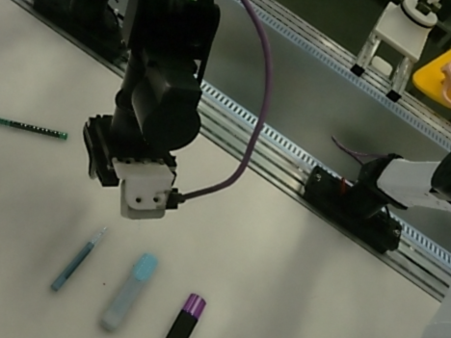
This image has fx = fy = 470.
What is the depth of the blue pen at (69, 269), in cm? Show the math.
Physical size ≈ 8.1 cm
Endpoints: (53, 289), (92, 242)
Size in pixels = √((92 − 53)² + (289 − 242)²) = 61 px
Depth = focal length × physical size / size in pixels = 470 × 8.1 / 61 = 62.4 cm
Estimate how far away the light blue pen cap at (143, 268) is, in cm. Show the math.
Physical size ≈ 4.2 cm
Endpoints: (136, 279), (153, 255)
Size in pixels = √((153 − 136)² + (279 − 255)²) = 29 px
Depth = focal length × physical size / size in pixels = 470 × 4.2 / 29 = 68.1 cm
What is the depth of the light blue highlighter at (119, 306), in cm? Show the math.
Physical size ≈ 7.2 cm
Endpoints: (106, 327), (136, 280)
Size in pixels = √((136 − 106)² + (327 − 280)²) = 56 px
Depth = focal length × physical size / size in pixels = 470 × 7.2 / 56 = 60.4 cm
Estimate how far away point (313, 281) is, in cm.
76.7
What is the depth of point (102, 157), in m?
0.542
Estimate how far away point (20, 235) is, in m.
0.619
